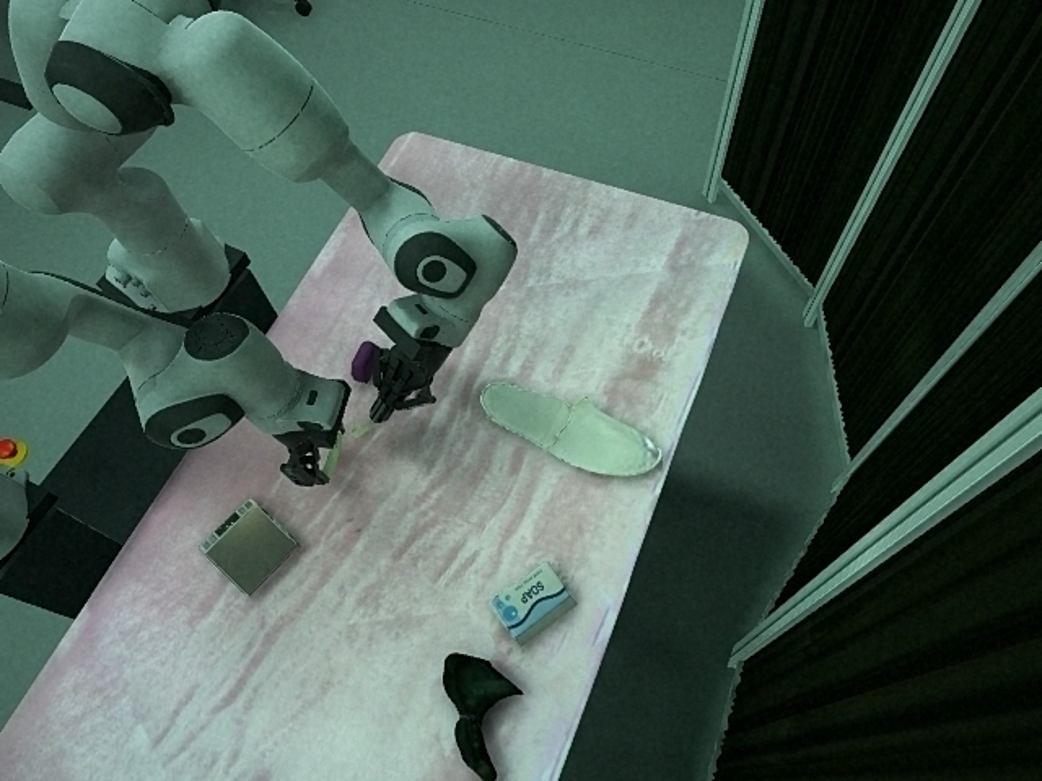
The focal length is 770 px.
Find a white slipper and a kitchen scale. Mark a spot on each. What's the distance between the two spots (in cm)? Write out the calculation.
White slipper: at (616, 443), depth ≈ 116.2 cm
Kitchen scale: at (248, 539), depth ≈ 112.3 cm
Difference in the image plane ≈ 56.0 cm
Depth difference = 116.2 - 112.3 = 3.9 cm
Distance = √(difference in the image plane² + depth difference²) = √(56.0² + 3.9²) = 56.1 cm
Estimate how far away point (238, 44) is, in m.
0.749
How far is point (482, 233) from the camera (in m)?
1.018
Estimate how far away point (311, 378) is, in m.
0.998
